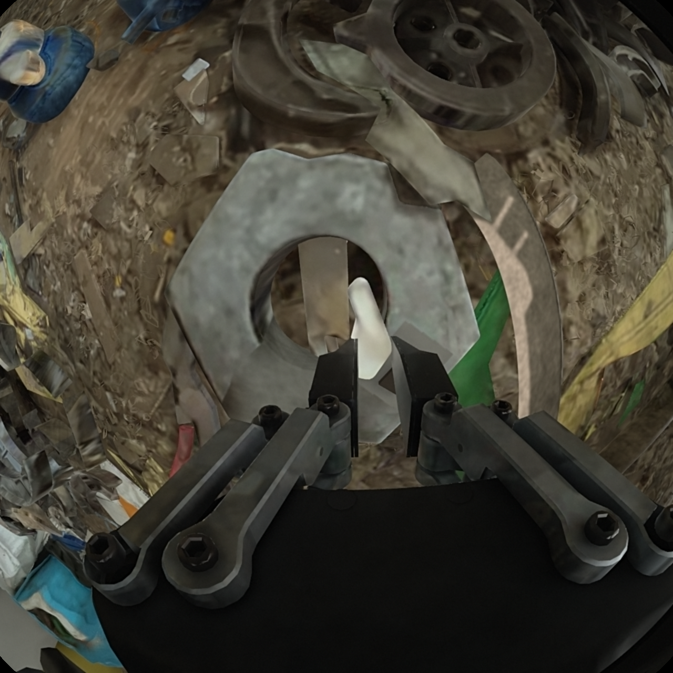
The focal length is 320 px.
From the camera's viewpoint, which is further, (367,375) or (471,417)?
(367,375)

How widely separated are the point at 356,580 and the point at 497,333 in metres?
0.195

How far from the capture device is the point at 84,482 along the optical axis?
0.799 ft

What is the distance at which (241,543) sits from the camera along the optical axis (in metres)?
0.033

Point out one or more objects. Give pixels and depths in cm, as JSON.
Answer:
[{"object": "blue container", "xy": [70, 91], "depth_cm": 15.5}, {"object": "white plastic fragment", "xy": [357, 292], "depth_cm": 12.4}, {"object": "curved metal strip", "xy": [589, 134], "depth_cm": 13.3}]

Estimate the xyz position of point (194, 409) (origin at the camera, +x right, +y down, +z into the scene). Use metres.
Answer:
(-0.106, 0.055, 0.219)

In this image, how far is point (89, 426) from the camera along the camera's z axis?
23.6 cm

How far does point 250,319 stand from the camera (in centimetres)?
17.0

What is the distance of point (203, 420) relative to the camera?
0.219m

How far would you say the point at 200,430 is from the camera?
8.72 inches

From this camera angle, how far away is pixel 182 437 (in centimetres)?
22.3

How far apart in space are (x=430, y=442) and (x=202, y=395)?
7.50 inches

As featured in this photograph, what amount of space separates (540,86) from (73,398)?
1.456 ft

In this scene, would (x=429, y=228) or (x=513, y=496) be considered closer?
(x=513, y=496)

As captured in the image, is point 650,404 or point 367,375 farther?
point 650,404

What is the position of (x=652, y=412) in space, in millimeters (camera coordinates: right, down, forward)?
(283, 68, 180)

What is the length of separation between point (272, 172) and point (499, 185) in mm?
135

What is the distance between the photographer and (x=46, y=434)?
23.5 cm
